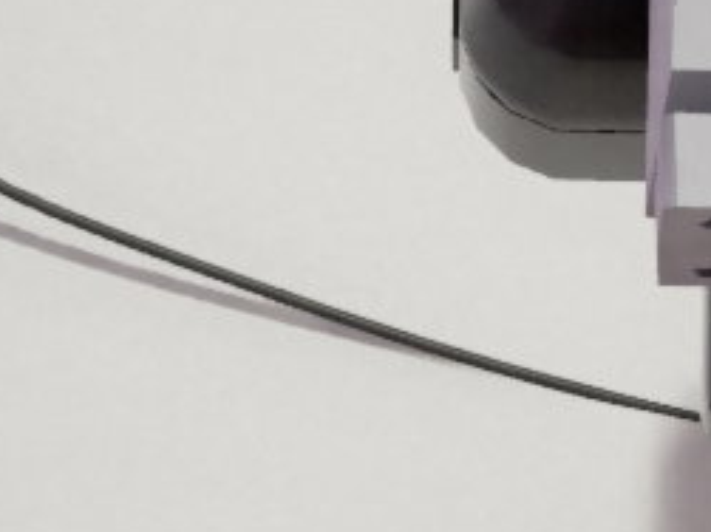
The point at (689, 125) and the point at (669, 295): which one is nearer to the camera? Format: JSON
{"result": "point at (689, 125)"}
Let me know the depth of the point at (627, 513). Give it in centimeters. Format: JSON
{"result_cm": 43.6}
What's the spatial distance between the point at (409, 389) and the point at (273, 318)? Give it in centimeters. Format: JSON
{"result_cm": 1.3}
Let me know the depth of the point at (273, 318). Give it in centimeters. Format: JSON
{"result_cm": 44.2}
